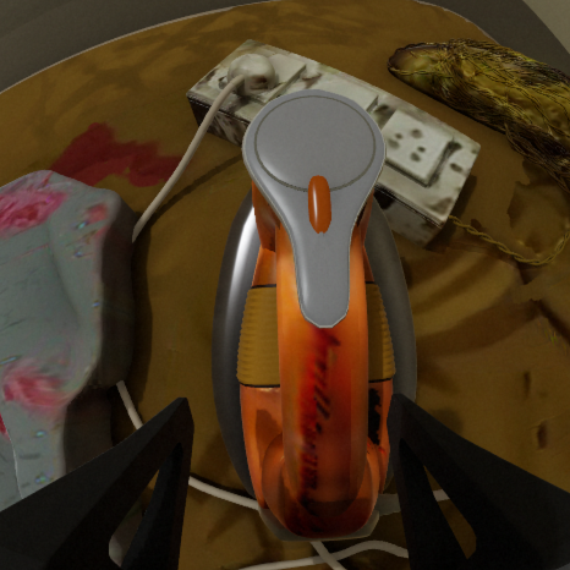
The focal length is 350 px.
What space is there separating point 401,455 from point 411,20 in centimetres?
46.3

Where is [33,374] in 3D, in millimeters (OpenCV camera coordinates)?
(-159, 53, 178)

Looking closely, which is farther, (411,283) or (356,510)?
(411,283)

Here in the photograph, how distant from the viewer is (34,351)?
0.616 ft

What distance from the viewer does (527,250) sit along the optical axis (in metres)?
0.24

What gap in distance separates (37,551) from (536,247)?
326 millimetres

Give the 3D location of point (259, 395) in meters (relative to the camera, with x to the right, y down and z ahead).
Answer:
(-0.012, 0.051, 0.157)

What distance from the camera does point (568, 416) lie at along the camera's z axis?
0.657ft

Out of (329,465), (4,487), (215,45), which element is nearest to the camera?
(329,465)

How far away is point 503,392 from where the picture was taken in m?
0.21

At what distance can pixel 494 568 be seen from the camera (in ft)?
0.13

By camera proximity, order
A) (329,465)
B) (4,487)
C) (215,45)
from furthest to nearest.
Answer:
(215,45)
(4,487)
(329,465)

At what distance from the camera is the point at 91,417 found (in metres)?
0.20

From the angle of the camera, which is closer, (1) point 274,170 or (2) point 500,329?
(1) point 274,170

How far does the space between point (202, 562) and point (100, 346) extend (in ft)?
0.56

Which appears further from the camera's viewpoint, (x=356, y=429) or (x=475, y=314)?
(x=475, y=314)

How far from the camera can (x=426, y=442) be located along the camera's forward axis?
75 mm

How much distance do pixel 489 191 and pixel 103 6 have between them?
1.975 ft

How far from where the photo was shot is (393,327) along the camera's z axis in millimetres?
175

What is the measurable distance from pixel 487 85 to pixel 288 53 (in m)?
0.18

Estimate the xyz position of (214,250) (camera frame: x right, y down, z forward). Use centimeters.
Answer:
(-5.1, -2.6, 25.4)

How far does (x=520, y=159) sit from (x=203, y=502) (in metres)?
0.39

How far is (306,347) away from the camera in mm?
110
